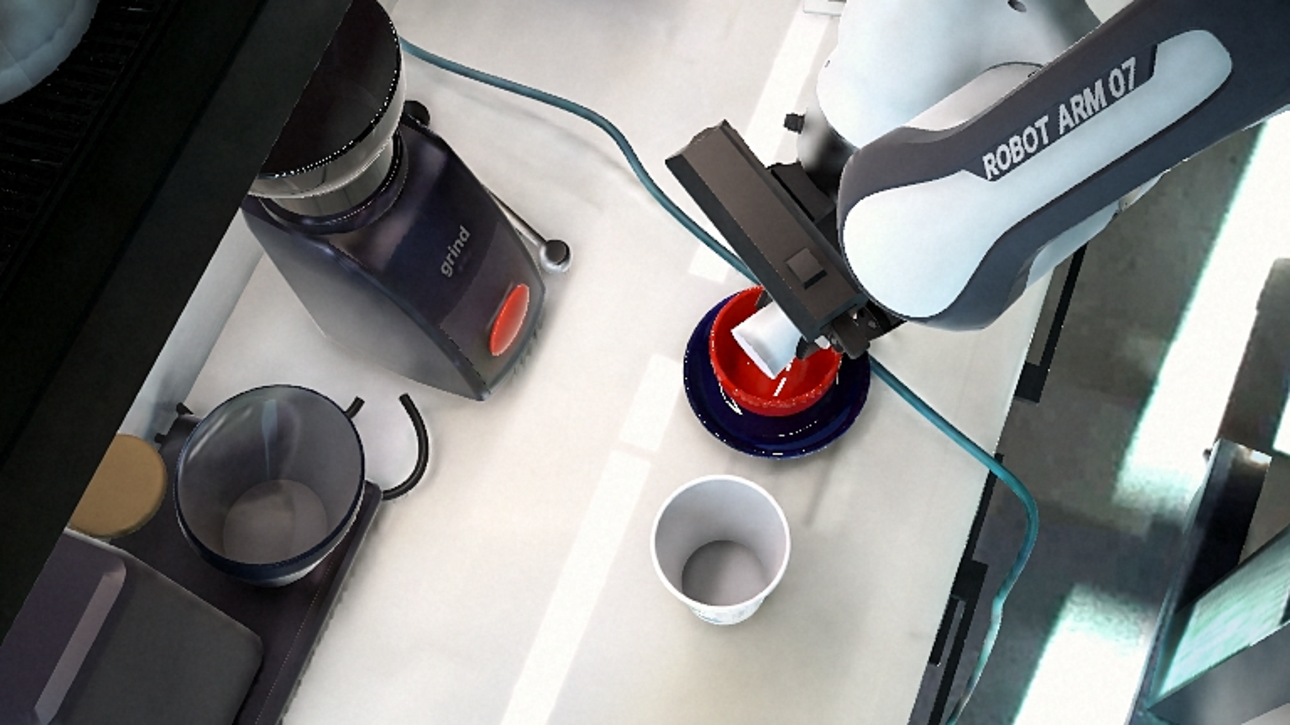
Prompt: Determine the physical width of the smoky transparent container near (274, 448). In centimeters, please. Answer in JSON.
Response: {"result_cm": 13.2}

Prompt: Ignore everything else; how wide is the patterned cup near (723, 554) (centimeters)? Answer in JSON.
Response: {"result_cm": 8.8}

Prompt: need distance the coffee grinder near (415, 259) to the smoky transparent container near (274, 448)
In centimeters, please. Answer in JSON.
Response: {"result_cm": 19.1}

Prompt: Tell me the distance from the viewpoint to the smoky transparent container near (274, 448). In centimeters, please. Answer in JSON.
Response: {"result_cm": 101.5}

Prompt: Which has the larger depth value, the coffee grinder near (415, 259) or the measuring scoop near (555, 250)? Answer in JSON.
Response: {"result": "measuring scoop"}

